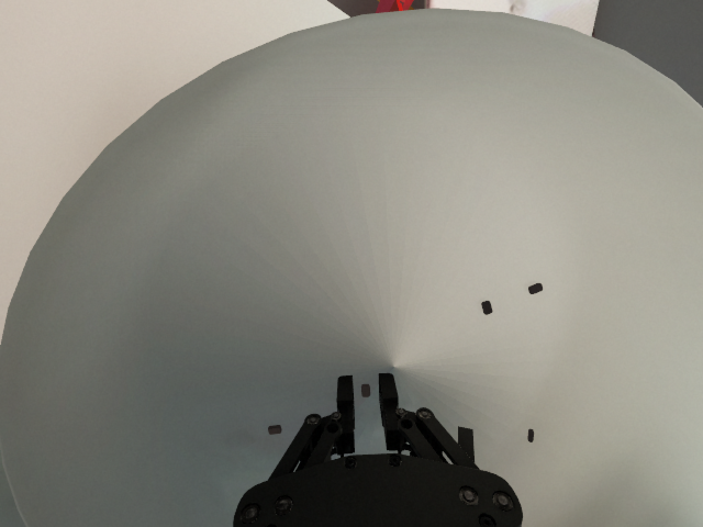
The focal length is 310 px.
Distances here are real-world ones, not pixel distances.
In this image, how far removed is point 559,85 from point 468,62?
0.102 ft

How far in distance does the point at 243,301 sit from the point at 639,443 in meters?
0.218

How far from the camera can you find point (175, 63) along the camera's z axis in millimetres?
205

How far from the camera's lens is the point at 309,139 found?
0.472 ft

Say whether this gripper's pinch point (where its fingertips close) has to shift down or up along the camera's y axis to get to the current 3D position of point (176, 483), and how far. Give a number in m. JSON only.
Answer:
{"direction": "down", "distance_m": 0.048}

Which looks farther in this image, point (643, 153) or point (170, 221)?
point (170, 221)

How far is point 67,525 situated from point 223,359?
7.6cm

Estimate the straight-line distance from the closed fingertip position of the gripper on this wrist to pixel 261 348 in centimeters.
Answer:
6.0

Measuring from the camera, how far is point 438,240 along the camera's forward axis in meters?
0.156

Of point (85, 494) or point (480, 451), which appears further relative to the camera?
point (480, 451)

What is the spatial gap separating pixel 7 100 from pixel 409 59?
270mm

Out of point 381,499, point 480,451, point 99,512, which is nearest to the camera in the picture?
point 381,499

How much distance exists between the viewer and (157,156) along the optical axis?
3.56 inches

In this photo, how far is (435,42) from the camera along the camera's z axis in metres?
0.085

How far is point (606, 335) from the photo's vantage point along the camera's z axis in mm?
181

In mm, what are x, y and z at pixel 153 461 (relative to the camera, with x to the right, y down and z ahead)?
(-100, 100, 155)

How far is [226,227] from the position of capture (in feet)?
0.489

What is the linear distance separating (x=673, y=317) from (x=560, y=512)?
0.126 meters

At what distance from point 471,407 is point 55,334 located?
7.73 inches

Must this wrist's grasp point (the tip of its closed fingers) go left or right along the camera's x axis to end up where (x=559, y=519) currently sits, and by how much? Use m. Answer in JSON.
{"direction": "right", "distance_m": 0.110}

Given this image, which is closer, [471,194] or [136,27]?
[471,194]

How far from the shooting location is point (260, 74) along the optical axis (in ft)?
0.264

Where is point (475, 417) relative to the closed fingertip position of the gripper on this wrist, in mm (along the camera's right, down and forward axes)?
(66, 25, 20)

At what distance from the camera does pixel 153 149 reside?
86 mm

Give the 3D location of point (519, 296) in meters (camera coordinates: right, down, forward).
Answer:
(0.092, 0.018, 0.168)

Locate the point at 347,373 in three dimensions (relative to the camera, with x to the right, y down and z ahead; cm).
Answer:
(-0.2, 5.9, 16.5)

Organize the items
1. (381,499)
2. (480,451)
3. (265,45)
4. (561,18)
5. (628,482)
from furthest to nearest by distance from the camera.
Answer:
(561,18)
(480,451)
(628,482)
(381,499)
(265,45)
